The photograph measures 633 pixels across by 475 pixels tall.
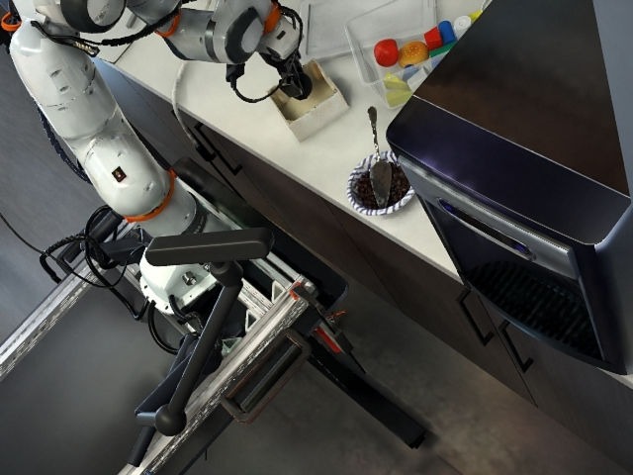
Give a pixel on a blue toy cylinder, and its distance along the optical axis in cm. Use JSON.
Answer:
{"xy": [446, 30], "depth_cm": 188.3}

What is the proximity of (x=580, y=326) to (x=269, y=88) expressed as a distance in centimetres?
93.6

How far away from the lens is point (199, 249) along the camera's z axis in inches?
44.61

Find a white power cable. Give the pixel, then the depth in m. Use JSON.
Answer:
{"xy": [174, 89], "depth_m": 2.141}

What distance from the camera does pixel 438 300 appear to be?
198.8 cm

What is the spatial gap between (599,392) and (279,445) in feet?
3.814

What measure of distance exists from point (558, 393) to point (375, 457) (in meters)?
0.696

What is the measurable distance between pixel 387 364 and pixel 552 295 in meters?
1.084

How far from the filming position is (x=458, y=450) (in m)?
2.346

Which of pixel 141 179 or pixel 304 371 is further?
pixel 304 371

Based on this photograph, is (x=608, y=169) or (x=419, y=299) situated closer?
(x=608, y=169)

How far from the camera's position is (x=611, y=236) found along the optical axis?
1.071 metres

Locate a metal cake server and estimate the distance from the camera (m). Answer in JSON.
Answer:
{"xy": [379, 182], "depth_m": 1.756}

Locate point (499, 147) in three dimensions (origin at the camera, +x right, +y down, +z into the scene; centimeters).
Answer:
(24.6, -12.0, 118.1)

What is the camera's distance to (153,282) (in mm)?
1739

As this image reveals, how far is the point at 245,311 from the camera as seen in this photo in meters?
1.768

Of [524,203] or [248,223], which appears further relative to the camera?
[248,223]

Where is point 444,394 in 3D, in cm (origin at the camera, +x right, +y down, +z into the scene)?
(35.4, 43.4, 243.9)

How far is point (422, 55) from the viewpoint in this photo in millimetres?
1888

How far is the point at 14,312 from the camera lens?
10.601ft
